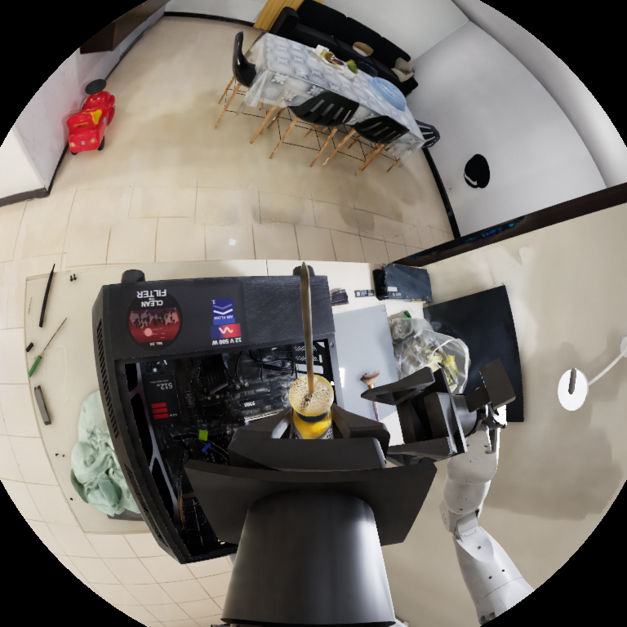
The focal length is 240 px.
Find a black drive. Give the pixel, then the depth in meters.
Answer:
(159,386), 0.386 meters

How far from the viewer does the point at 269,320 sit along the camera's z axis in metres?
0.341

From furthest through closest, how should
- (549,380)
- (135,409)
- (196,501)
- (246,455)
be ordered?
(549,380) → (196,501) → (135,409) → (246,455)

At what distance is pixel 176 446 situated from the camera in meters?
0.384

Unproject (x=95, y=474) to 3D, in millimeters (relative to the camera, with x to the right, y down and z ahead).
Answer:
(-428, 318, 266)

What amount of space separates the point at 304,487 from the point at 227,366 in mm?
431

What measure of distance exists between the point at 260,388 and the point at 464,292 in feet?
2.353

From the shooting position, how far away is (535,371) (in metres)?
0.512

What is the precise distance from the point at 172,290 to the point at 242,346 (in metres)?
0.120

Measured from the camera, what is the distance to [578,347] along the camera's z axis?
1.280ft

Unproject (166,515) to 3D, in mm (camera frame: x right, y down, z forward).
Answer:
(-208, 287, 217)

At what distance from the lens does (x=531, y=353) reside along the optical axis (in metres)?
0.530

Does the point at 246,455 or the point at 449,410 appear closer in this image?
the point at 246,455

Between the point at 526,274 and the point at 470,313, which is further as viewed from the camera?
the point at 470,313

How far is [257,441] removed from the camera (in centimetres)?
10.0

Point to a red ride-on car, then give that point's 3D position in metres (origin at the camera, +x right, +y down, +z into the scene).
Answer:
[99, 137], at (-1.397, -1.147, 0.844)

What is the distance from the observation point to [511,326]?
1.873 feet

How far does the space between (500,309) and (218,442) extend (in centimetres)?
83.4

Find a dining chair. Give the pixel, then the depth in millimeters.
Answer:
(384, 118), 1345 millimeters

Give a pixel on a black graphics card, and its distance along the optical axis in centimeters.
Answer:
(391,277), 70.2 centimeters

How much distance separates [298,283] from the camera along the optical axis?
0.372 metres
